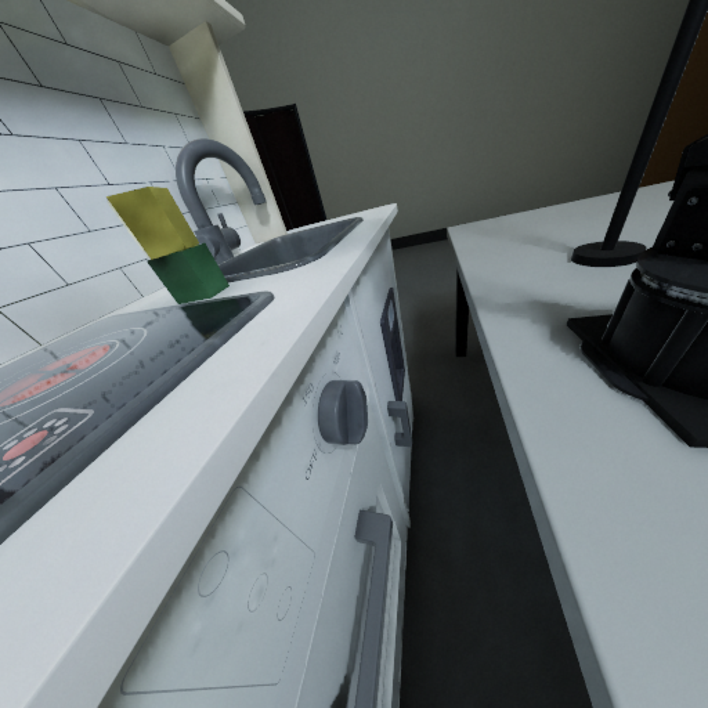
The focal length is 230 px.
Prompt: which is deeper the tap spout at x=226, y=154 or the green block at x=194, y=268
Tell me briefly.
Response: The tap spout is farther.

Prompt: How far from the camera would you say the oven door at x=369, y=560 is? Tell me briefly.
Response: I'd say 9.9 in.

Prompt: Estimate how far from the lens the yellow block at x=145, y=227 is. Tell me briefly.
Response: Somewhere near 6.4 in.

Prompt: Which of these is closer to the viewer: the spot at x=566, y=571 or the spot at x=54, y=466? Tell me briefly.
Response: It looks like the spot at x=54, y=466 is nearer.

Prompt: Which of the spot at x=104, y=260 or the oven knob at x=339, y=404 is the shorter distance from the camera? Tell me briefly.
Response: the oven knob at x=339, y=404

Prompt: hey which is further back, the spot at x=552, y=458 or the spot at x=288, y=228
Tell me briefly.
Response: The spot at x=288, y=228 is more distant.

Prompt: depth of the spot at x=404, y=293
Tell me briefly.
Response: The camera is 56.4 in from the spot at x=404, y=293.

